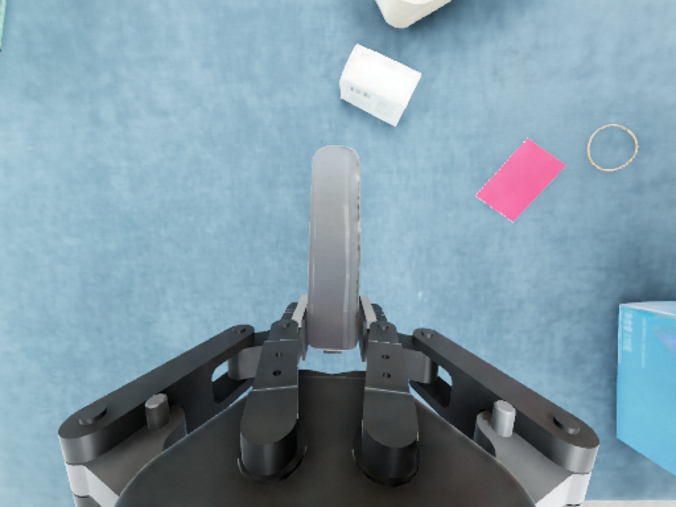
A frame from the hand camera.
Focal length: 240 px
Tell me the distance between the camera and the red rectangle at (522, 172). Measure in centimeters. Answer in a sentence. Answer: The z-distance from the camera to the red rectangle at (522, 172) is 23.4 centimeters.
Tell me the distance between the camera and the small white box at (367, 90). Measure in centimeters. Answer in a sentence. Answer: The z-distance from the camera to the small white box at (367, 90) is 19.9 centimeters.
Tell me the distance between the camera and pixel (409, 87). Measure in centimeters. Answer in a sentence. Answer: The z-distance from the camera to pixel (409, 87) is 19.8 centimeters.
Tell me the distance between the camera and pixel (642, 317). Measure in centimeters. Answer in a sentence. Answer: The z-distance from the camera to pixel (642, 317) is 22.3 centimeters.
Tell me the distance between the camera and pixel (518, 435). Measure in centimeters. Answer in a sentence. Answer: The z-distance from the camera to pixel (518, 435) is 6.7 centimeters.
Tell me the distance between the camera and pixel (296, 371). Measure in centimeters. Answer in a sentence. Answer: The z-distance from the camera to pixel (296, 371) is 7.2 centimeters.
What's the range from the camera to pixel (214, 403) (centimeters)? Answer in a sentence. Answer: The distance from the camera to pixel (214, 403) comes out to 8.8 centimeters.
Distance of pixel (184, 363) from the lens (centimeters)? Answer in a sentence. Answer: The camera sees pixel (184, 363) at a depth of 8.2 centimeters.
